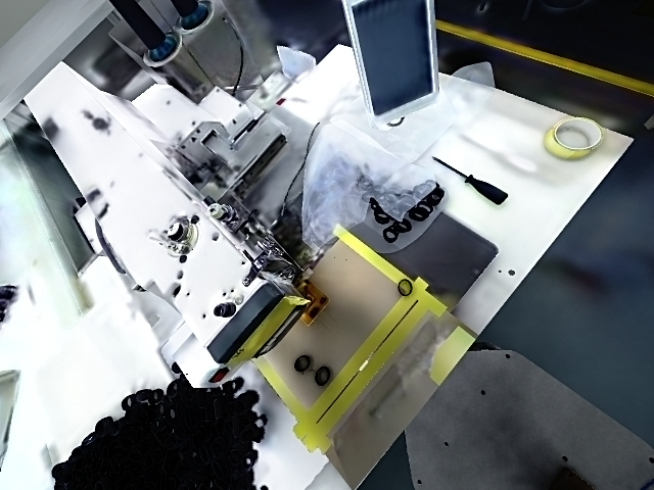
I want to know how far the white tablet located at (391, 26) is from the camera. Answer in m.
Approx. 0.386 meters.

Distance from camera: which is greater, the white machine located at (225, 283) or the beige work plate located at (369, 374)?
The beige work plate.

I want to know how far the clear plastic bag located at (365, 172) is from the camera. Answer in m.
Approx. 0.503 meters.

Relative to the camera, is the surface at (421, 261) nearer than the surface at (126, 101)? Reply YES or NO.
YES.

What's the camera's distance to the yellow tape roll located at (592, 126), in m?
Approx. 0.459 meters.

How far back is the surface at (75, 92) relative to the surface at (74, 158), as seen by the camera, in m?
Approx. 0.075 meters.

